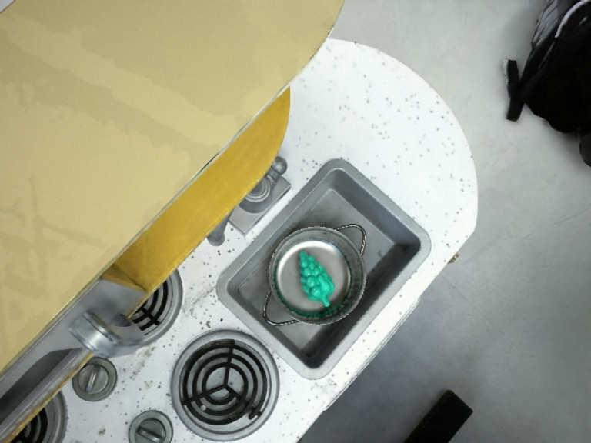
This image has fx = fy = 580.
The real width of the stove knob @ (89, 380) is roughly 0.04 metres.
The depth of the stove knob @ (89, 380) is 0.69 metres.
